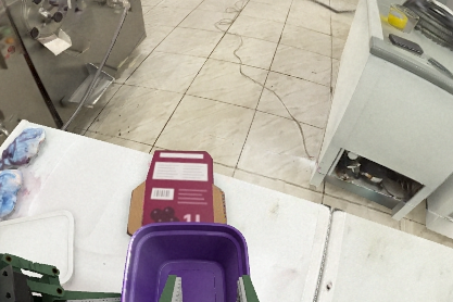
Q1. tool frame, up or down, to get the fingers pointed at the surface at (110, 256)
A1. down

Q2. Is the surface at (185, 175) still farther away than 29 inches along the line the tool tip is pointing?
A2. No.

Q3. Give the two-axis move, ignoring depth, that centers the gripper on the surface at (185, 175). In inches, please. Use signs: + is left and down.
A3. 1.6, -0.7

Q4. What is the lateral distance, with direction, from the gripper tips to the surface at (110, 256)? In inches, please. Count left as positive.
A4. 5.9

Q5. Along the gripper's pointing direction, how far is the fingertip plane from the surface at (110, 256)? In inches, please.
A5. 8.5

